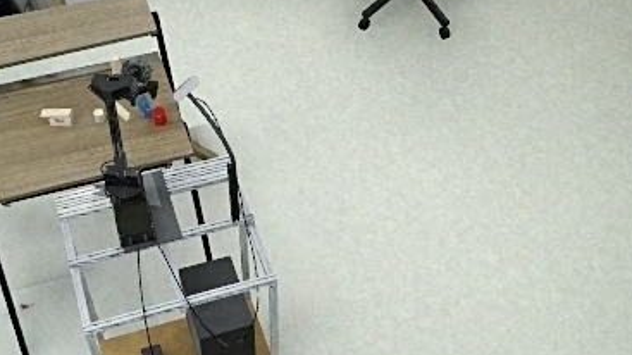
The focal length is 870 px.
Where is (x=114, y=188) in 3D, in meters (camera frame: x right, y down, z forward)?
(-0.534, 0.030, 2.318)

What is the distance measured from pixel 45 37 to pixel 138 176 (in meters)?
0.617

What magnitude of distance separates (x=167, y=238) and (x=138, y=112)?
482 mm

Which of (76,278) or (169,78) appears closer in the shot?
(76,278)

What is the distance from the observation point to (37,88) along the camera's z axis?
2.668 m

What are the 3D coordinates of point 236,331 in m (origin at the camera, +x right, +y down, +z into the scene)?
(-0.223, 0.433, 2.440)

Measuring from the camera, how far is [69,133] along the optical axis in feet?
8.377

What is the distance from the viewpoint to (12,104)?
8.606 ft

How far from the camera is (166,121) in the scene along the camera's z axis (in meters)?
2.585

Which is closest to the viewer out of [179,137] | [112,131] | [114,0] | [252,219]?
[112,131]

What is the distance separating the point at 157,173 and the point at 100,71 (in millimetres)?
469

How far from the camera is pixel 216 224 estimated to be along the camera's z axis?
7.761 feet

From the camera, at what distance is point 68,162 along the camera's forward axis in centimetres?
248.1

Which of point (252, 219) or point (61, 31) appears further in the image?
point (61, 31)

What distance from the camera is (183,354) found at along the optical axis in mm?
2708

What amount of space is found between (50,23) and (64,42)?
100mm

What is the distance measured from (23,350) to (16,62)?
3.088 feet

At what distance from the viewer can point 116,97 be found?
2151 millimetres

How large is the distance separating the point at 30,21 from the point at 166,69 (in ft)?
1.392

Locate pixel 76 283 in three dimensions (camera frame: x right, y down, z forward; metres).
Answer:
(-0.619, 0.274, 2.256)

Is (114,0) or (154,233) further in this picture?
(114,0)

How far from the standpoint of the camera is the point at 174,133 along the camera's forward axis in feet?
8.415

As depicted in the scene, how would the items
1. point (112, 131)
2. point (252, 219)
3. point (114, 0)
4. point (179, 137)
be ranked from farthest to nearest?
1. point (114, 0)
2. point (179, 137)
3. point (252, 219)
4. point (112, 131)
